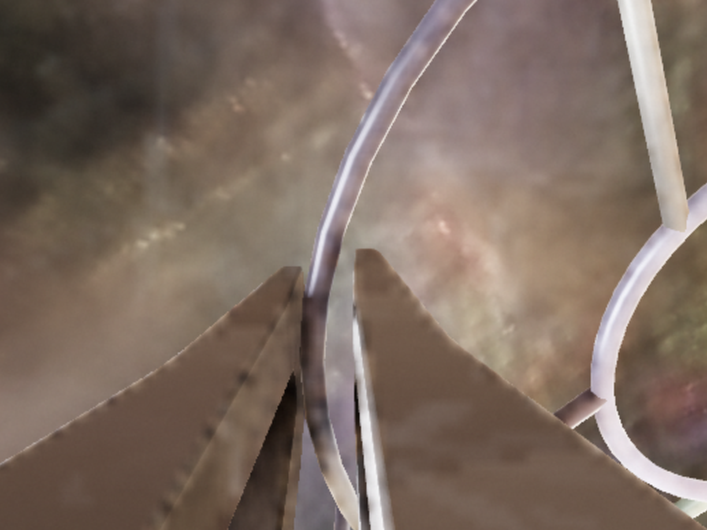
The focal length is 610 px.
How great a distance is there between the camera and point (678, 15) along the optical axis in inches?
4.73

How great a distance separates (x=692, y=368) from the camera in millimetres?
155

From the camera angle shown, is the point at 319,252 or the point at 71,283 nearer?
the point at 319,252

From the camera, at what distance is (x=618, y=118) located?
13.0 centimetres

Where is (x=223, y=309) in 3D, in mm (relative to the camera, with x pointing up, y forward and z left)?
(-9, 124, 26)

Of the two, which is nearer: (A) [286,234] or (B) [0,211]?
(B) [0,211]

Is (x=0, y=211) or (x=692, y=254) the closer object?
(x=0, y=211)

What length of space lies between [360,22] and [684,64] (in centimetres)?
7.0

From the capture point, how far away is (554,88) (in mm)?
125

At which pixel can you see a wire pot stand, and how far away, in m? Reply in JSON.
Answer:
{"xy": [668, 180], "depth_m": 0.066}

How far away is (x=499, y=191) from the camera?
0.134 metres

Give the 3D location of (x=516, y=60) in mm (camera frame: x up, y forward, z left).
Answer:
(41, 121, -33)

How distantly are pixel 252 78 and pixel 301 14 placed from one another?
0.014m

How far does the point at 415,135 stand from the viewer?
12.4 centimetres

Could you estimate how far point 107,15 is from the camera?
0.304 feet

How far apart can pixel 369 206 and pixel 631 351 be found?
0.080 metres

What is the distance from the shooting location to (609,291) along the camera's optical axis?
0.487 ft

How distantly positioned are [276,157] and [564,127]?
0.203 feet
